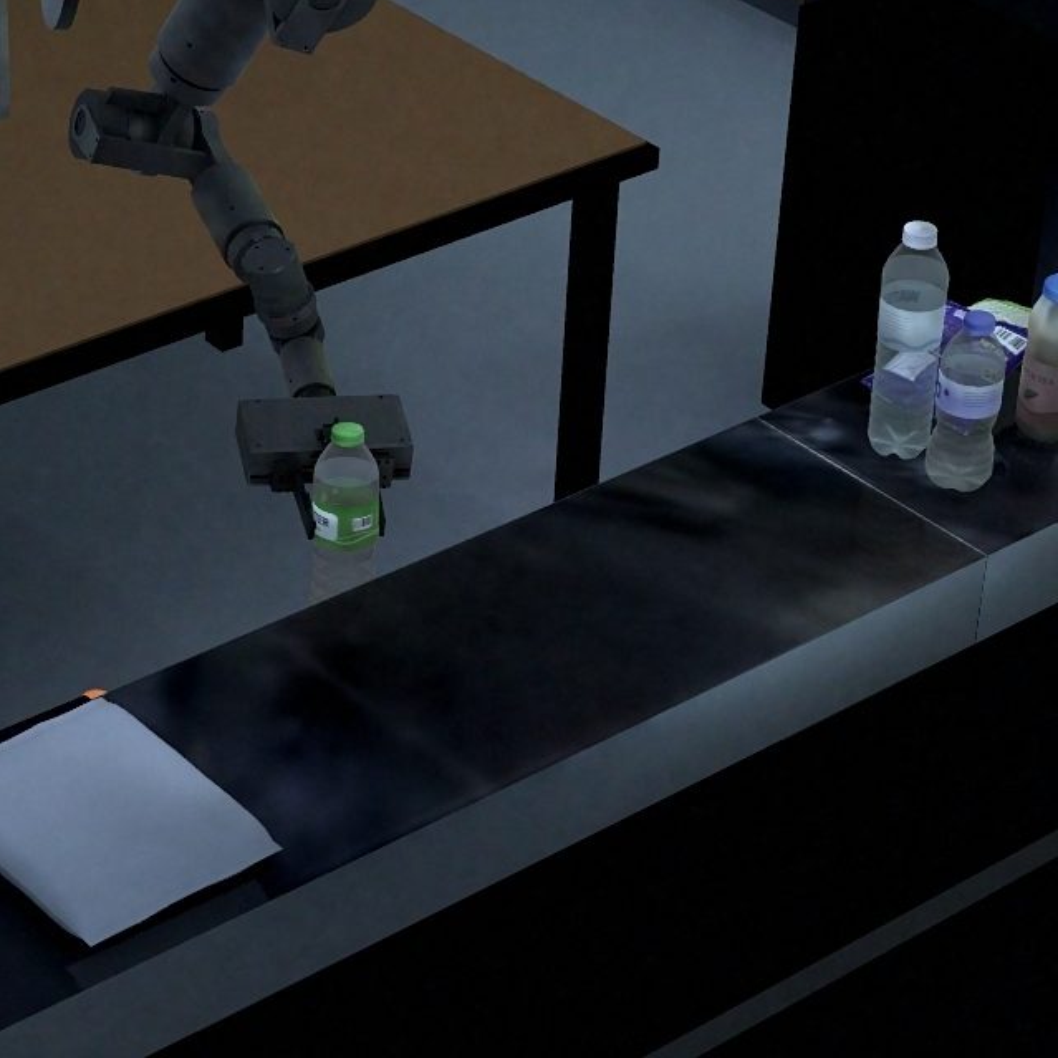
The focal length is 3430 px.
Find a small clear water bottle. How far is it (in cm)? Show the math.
Location: (962, 366)
Edges: (935, 405), (998, 415)
Size in pixels = √((998 - 935)² + (415 - 405)²) = 64 px
Actual size ≈ 6.0 cm
Distance from the camera = focal length · actual size / size in pixels = 3430 · 6.0 / 64 = 321.6 cm
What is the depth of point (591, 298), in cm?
497.8
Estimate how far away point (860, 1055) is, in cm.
346.2
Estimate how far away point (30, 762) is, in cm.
280.0
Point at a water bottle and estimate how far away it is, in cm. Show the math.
Location: (913, 290)
Edges: (876, 348), (938, 354)
Size in pixels = √((938 - 876)² + (354 - 348)²) = 62 px
Actual size ≈ 5.9 cm
Distance from the camera = focal length · actual size / size in pixels = 3430 · 5.9 / 62 = 326.4 cm
